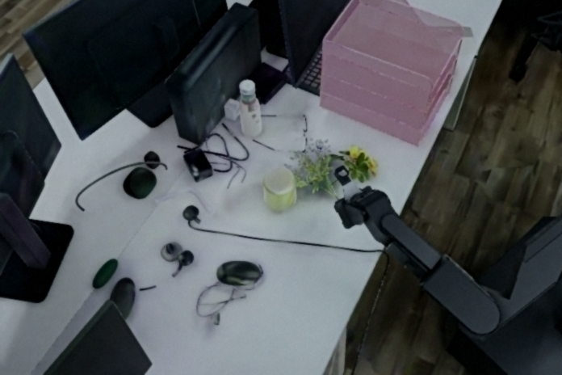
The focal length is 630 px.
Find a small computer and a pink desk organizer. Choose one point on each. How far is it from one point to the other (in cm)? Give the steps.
Small computer: at (237, 51), depth ≈ 175.7 cm
Pink desk organizer: at (382, 61), depth ≈ 159.5 cm
Gap in the image plane ≈ 38.9 cm
Depth gap = 175.7 - 159.5 = 16.2 cm
Straight-line distance = √(gap in the image plane² + depth gap²) = √(38.9² + 16.2²) = 42.1 cm
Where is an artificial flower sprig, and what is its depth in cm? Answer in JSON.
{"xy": [320, 163], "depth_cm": 168.0}
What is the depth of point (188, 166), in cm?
169.9
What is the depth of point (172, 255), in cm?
156.2
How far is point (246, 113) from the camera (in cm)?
170.7
